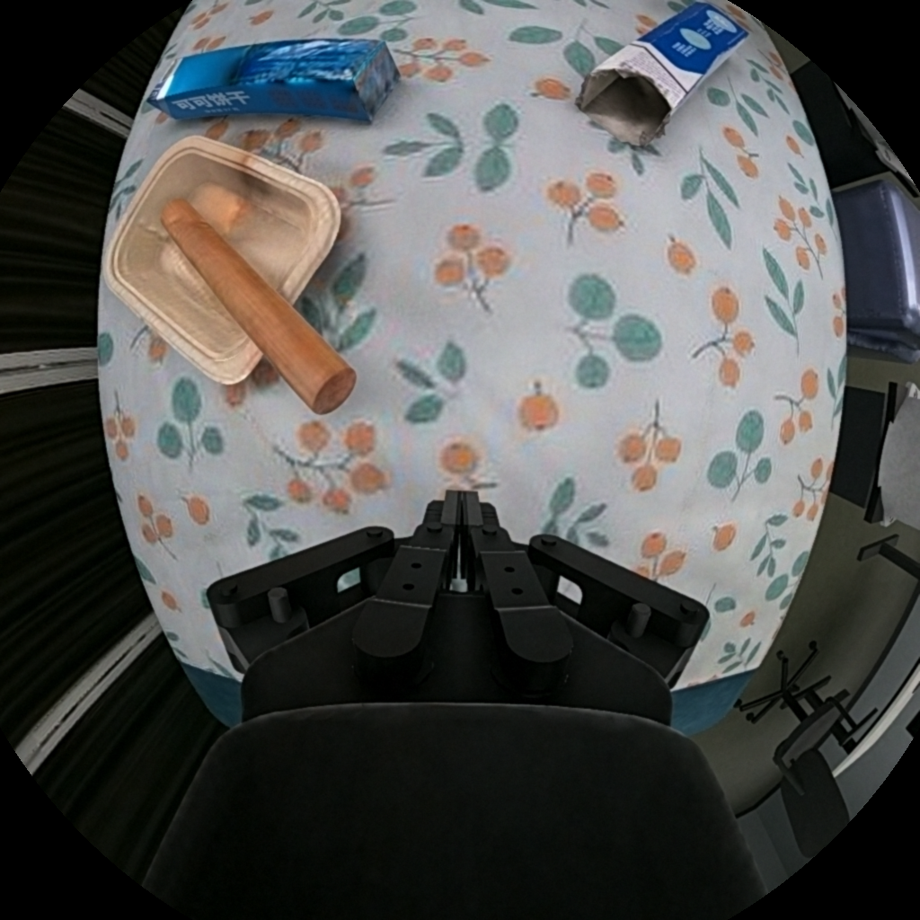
Operator check: the blue box at (331, 92) left or right of TCP?
=> Confirmed: left.
How far ahead of the fingertips is the blue toothpaste box at (639, 101), measured along the gripper's pointing direction in mm?
=> That'd be 79 mm.
Advance the TCP 60 mm along its approach direction: would it remain short of the brown wooden rolling pin at (219, 262)? Reply YES or NO.
=> NO
